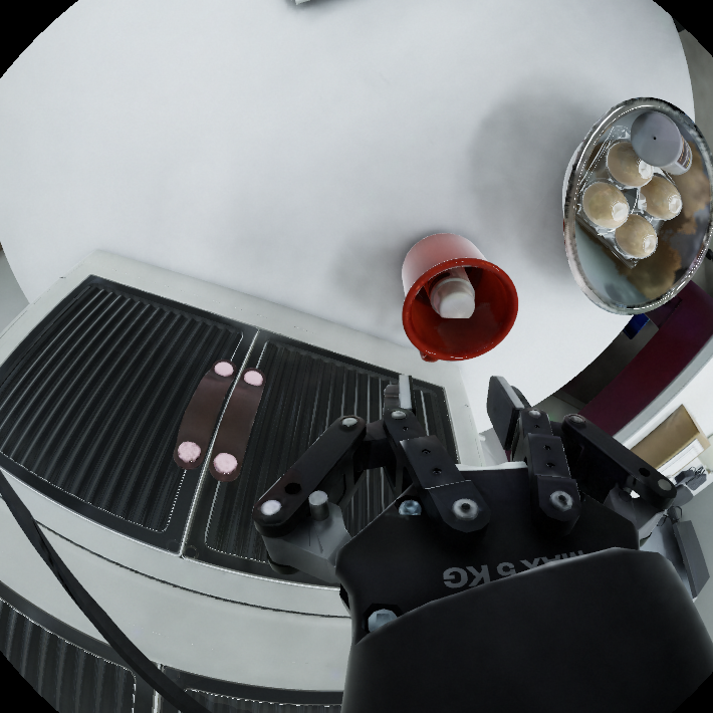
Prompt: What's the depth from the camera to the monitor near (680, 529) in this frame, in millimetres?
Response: 755

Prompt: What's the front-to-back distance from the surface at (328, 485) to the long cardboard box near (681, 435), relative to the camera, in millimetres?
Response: 301

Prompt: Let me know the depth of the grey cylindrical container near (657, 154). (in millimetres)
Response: 121

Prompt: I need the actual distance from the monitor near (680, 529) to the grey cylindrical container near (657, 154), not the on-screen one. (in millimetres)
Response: 1701

